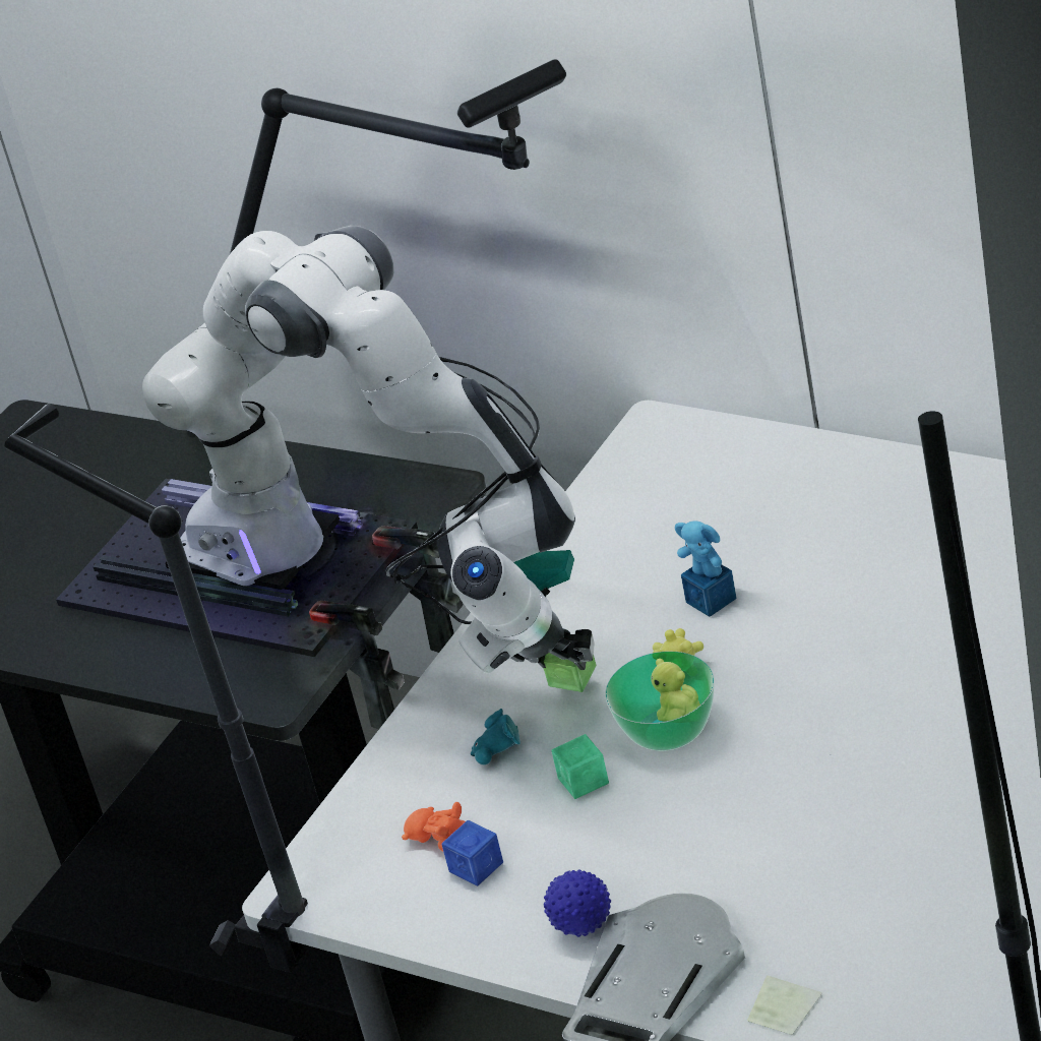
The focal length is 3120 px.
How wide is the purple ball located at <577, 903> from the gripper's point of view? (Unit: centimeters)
It's about 8 centimetres across.
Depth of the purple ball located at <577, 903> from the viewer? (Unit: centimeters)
Roughly 397 centimetres.
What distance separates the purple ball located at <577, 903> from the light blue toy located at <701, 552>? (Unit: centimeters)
67 centimetres
